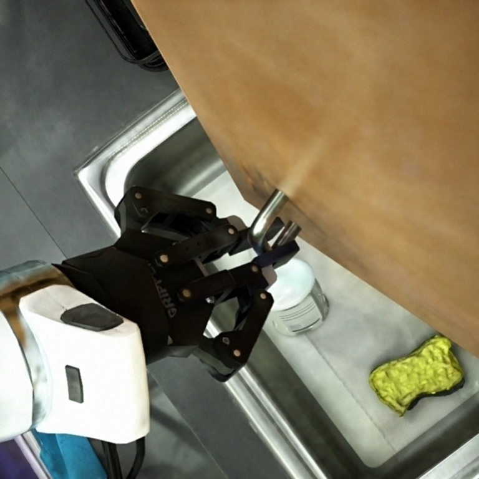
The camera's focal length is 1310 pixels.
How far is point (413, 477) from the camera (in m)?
1.495
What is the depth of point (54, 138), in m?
1.517
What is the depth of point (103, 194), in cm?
149.1
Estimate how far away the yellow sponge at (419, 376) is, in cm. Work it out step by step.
Physical span ≈ 10.2 cm
Edges: (379, 399), (455, 357)
Span in pixels = √((455 − 379)² + (399 − 357)²) = 87 px
Depth = focal length × physical span / span in pixels = 1310 × 10.2 / 87 = 153.6 cm
